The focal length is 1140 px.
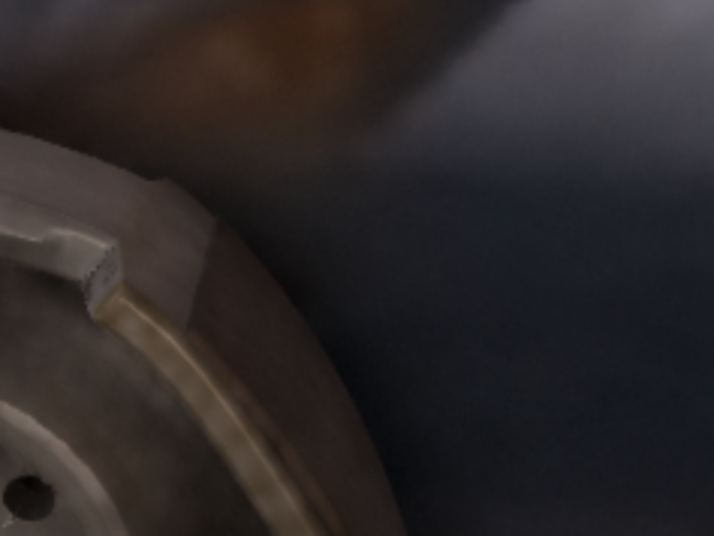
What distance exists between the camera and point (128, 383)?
0.079 metres

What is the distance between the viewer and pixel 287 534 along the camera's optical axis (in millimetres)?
72

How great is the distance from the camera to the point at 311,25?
0.087 m

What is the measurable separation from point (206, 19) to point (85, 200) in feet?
0.065

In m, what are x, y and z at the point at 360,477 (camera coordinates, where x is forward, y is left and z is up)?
(0.085, 0.000, -0.015)

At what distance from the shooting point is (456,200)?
0.302 feet

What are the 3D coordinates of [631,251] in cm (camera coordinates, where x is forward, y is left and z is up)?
(9.4, -2.2, 0.1)

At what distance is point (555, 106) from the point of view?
0.090 meters

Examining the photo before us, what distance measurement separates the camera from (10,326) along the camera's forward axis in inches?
3.01

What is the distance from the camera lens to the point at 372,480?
0.292 ft

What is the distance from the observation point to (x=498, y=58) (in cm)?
8.8

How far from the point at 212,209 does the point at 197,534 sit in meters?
0.026

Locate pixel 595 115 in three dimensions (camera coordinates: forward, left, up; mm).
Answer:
(90, -18, 12)

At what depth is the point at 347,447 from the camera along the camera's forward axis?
85 millimetres

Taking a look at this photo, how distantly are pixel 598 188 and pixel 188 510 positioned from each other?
0.040 metres
